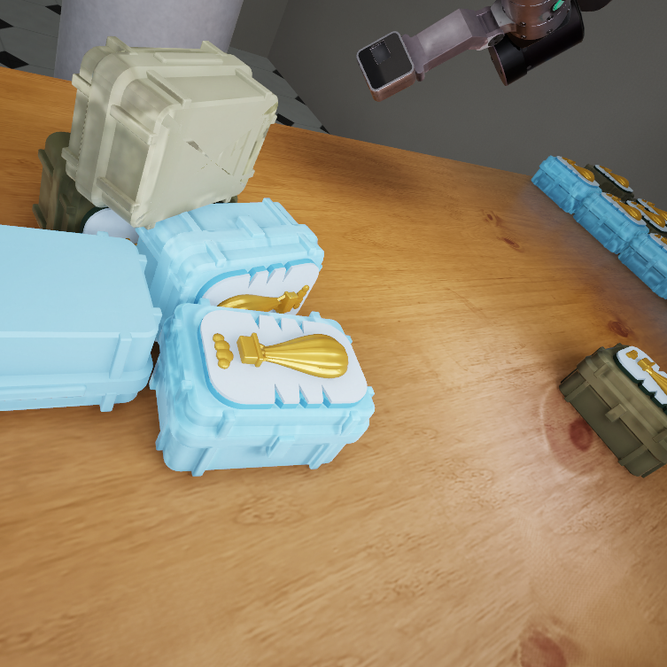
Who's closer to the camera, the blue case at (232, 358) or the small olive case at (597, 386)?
the blue case
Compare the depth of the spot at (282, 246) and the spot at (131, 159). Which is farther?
the spot at (282, 246)
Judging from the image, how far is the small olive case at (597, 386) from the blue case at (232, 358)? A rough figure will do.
roughly 13 inches
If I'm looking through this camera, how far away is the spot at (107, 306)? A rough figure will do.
roughly 8 inches
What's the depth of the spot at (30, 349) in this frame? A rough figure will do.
roughly 8 inches
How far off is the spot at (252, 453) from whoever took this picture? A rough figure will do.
roughly 9 inches
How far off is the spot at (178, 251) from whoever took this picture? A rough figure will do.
roughly 10 inches
